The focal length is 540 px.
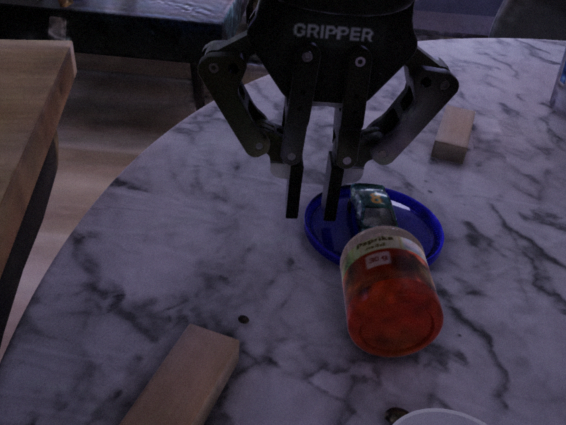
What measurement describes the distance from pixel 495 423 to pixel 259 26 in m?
0.209

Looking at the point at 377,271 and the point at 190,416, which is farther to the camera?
the point at 377,271

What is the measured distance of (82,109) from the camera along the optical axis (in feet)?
6.867

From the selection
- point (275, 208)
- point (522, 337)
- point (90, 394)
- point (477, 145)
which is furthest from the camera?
point (477, 145)

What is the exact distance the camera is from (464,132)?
436mm

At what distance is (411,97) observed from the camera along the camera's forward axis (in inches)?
11.71

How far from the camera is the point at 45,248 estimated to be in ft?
4.683

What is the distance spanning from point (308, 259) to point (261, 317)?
0.178ft

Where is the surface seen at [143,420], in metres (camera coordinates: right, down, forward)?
(-0.053, 0.080, 0.209)

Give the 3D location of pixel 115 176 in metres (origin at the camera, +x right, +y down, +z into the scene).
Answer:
(-0.532, -0.115, 1.731)

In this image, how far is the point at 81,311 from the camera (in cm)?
27.2

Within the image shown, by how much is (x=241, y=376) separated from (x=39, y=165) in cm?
17.9

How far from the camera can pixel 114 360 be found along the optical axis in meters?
0.249

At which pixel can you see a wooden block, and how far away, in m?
(207, 367), 0.231 m

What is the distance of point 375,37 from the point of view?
26.1cm

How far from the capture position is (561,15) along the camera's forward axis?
1.023 m

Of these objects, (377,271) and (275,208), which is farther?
(275,208)

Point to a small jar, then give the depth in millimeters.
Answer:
(373, 266), 253 millimeters

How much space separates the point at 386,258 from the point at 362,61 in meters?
0.095
